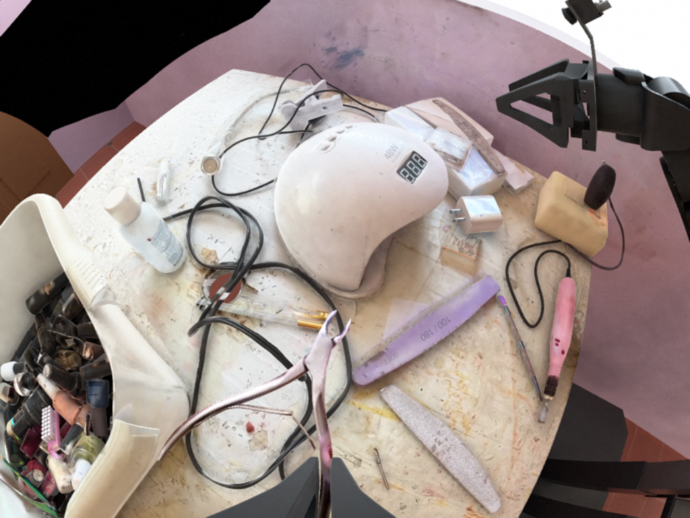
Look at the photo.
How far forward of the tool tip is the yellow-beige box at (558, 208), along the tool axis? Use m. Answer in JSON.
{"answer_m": 0.199}
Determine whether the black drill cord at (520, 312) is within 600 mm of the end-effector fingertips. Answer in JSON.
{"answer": true}
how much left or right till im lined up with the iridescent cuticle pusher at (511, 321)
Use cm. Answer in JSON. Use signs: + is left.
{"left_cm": -17.6}
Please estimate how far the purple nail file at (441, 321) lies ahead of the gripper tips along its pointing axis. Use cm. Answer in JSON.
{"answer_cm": 17.1}
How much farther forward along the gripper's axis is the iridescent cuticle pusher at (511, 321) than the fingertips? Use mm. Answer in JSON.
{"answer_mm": 179}
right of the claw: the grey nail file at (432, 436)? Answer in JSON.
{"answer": true}
